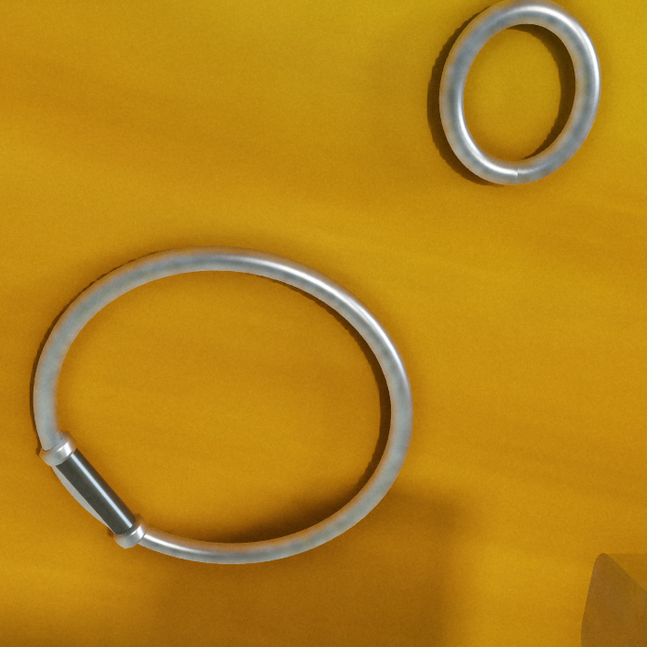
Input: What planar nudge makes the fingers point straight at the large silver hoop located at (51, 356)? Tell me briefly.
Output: I'd say 2.9 cm to the left and 1.3 cm up.
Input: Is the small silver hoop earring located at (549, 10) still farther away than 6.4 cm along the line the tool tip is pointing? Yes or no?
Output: No
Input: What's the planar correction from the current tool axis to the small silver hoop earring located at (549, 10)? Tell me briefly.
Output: Shift 3.0 cm to the right and 5.6 cm up.
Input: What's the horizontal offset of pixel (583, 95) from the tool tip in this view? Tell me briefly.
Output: Roughly 3.5 cm to the right.
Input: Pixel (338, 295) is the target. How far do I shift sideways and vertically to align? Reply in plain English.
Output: 0.8 cm to the right and 2.2 cm up, then it's aligned.
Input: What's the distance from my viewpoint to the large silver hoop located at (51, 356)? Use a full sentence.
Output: The large silver hoop located at (51, 356) sits about 12.5 cm away.
